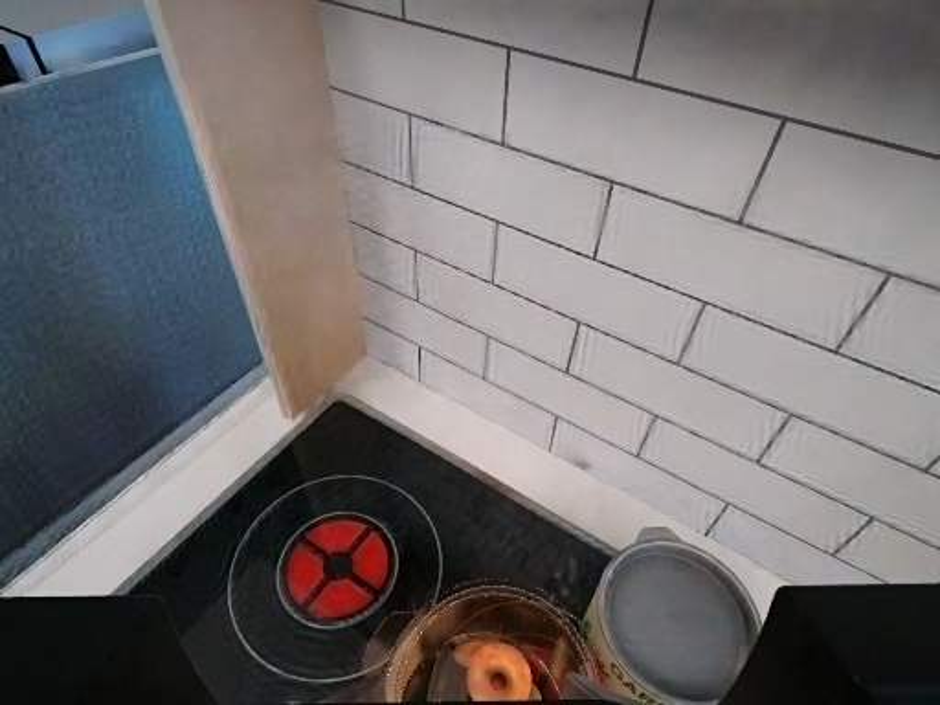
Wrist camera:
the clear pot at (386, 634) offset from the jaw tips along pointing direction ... 8 centimeters
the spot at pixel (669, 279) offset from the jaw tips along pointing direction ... 12 centimeters
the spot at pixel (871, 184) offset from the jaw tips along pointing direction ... 7 centimeters
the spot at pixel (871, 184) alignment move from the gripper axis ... 12 centimeters to the right / 12 centimeters up
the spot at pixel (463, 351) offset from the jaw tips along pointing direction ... 22 centimeters
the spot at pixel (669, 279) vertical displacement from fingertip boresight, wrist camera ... 8 centimeters up
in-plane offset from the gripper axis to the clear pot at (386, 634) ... 4 centimeters to the left / 6 centimeters down
